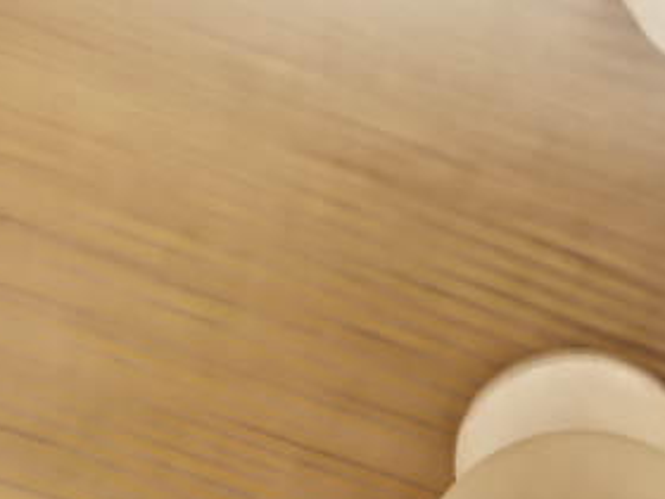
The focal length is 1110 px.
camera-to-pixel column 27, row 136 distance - 192 millimeters
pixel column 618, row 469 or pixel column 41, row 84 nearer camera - Pixel column 618, row 469
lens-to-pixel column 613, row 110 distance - 172 millimeters
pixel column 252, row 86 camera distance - 182 millimeters
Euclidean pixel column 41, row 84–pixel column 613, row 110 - 92 millimeters
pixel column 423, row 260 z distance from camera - 186 millimeters
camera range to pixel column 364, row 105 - 179 millimeters
